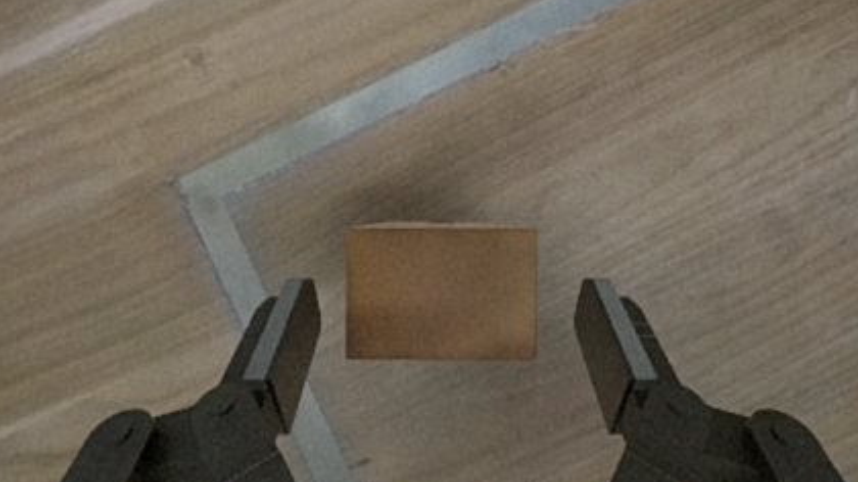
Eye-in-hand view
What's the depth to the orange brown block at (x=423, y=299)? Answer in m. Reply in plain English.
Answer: Seen from the camera, the orange brown block at (x=423, y=299) lies at a depth of 0.125 m.
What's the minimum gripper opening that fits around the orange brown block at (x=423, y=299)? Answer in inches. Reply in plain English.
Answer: The real width of the orange brown block at (x=423, y=299) is roughly 2.1 in.
